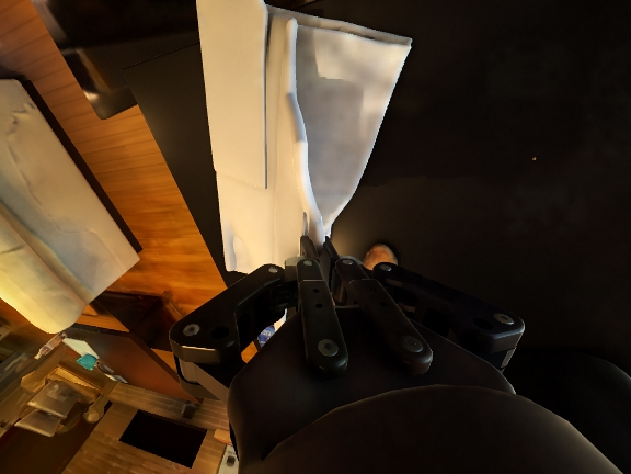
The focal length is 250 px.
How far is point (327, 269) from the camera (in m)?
0.147
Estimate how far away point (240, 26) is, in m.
0.172
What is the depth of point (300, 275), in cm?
11.6
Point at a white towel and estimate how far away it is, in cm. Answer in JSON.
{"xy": [305, 81], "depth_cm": 19.2}
